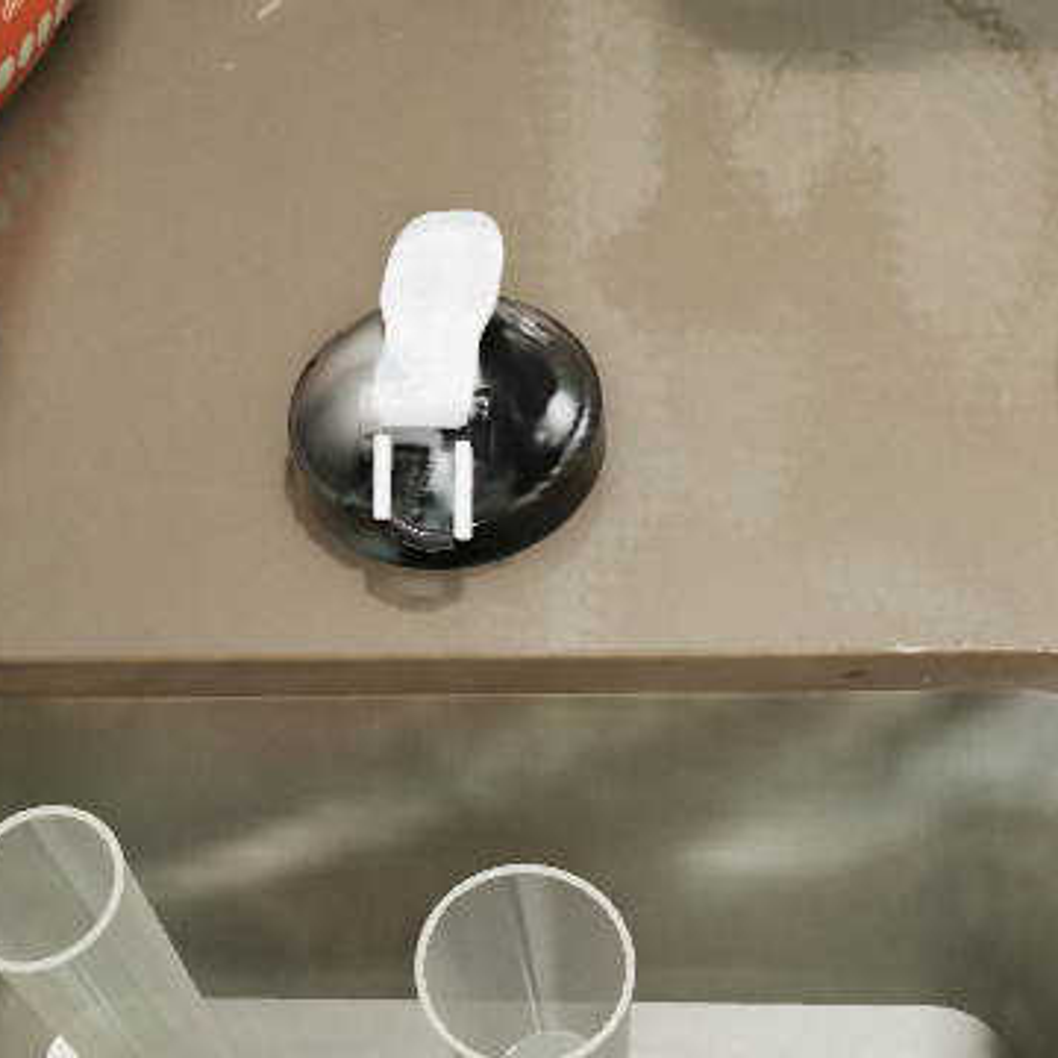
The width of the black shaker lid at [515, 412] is 97 mm.
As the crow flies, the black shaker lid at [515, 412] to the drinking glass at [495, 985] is 224 mm.
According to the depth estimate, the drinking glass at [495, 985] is 566 mm from the camera.
